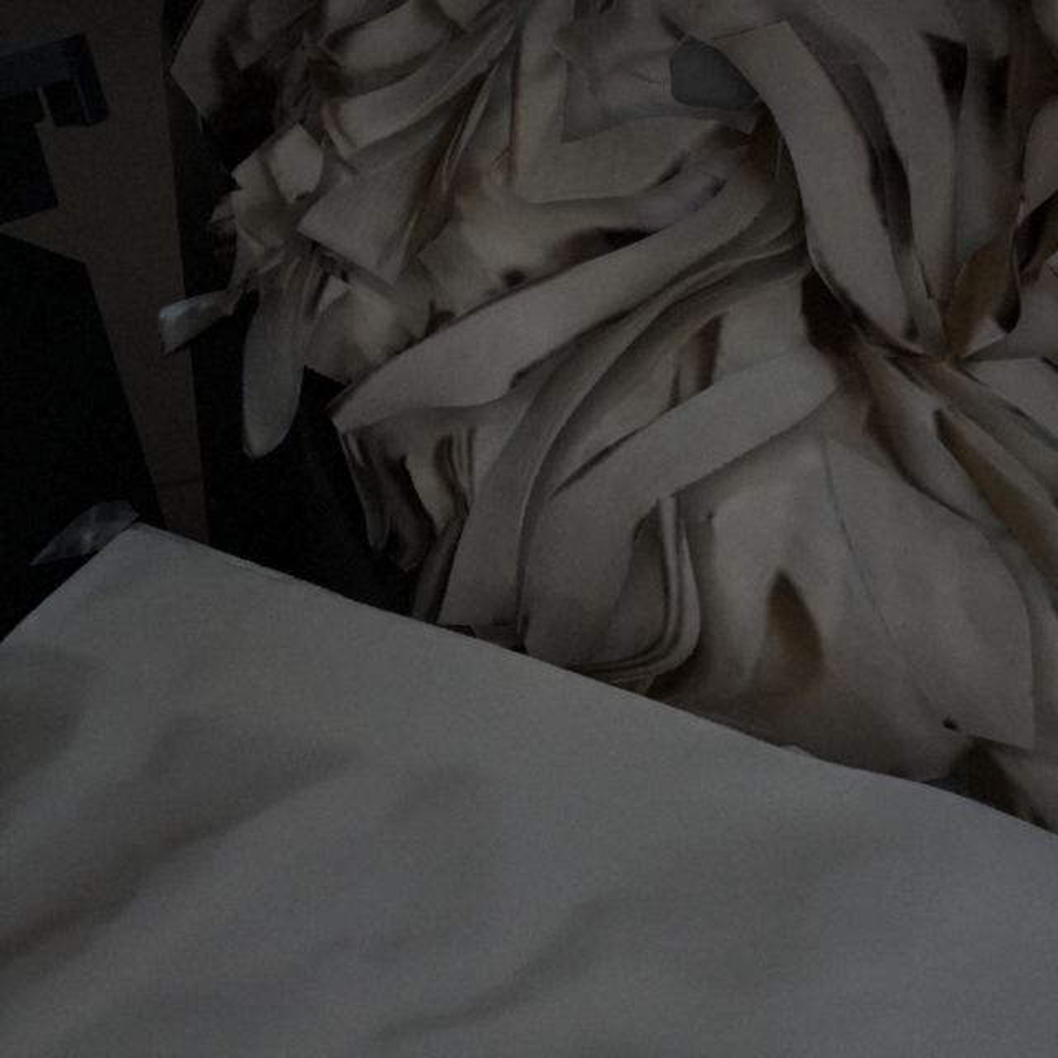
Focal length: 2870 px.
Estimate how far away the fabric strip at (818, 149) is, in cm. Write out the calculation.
True span ≈ 11.7 cm
Edges: (762, 26), (909, 350)
Apparent span = √((909 - 762)² + (350 - 26)²) = 356 px
Distance = focal length · true span / apparent span = 2870 · 11.7 / 356 = 94.3 cm
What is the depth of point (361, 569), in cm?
105.4
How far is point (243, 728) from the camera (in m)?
0.873
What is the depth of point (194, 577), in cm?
92.2
